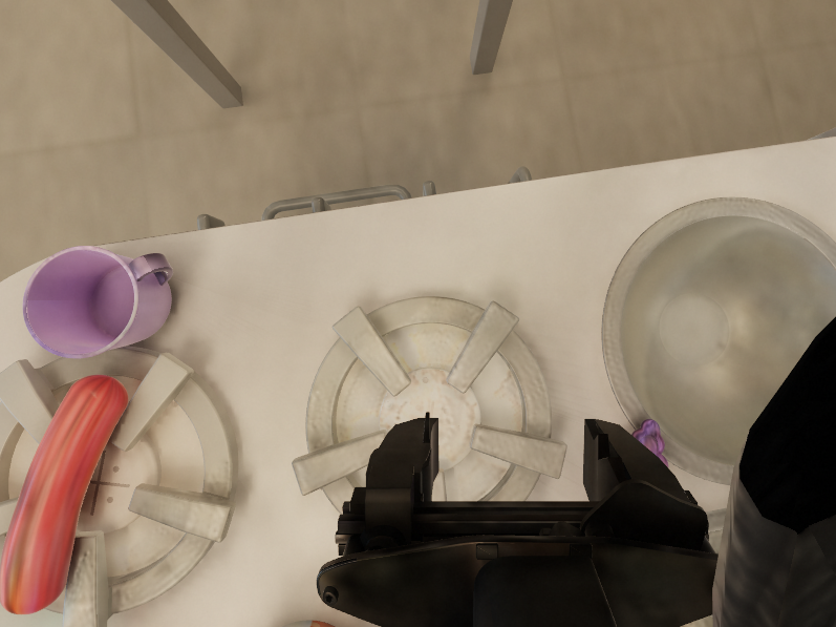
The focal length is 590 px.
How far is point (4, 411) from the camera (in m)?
0.30
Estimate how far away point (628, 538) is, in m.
0.15
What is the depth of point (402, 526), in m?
0.15
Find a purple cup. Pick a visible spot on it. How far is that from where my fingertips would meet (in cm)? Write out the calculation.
Where the fingertips would meet: at (509, 448), depth ≈ 20.3 cm
Purple cup: at (80, 307), depth ≈ 30.6 cm
Ahead = object depth - fingertip depth = 30.6 - 20.3 = 10.3 cm
Right of the fingertips ≈ -21.5 cm
Down from the fingertips ≈ -3.5 cm
Total distance = √(ahead² + right² + down²) = √(10.3² + (-21.5)² + (-3.5)²) = 24.1 cm
